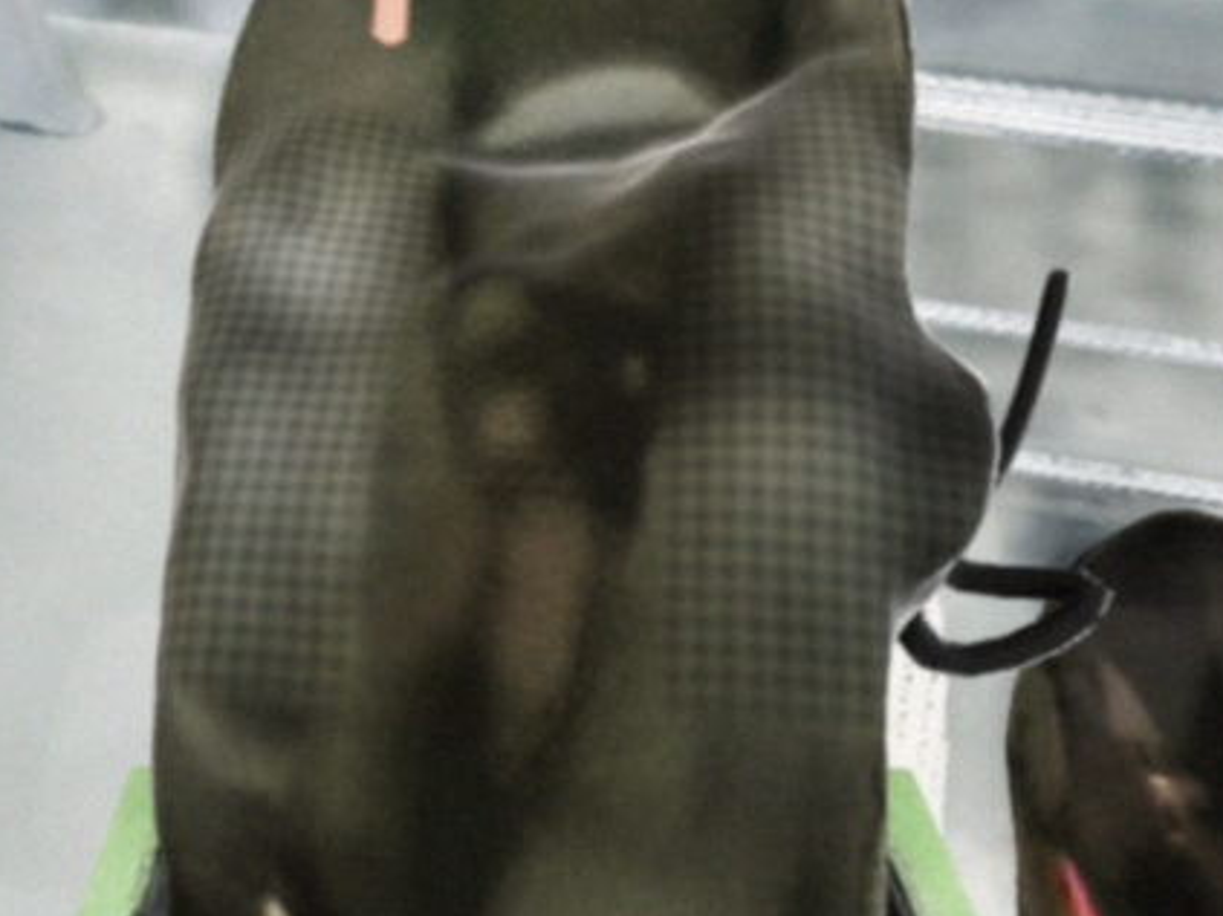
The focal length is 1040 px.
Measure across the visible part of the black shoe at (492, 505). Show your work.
Physical size ≈ 9.4 cm
Endpoints: (173, 494), (982, 522)
Size in the image = √((982 − 173)² + (522 − 494)²) = 809 px
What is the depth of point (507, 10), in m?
0.170
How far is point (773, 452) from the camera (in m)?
0.113
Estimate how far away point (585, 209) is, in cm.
14.3
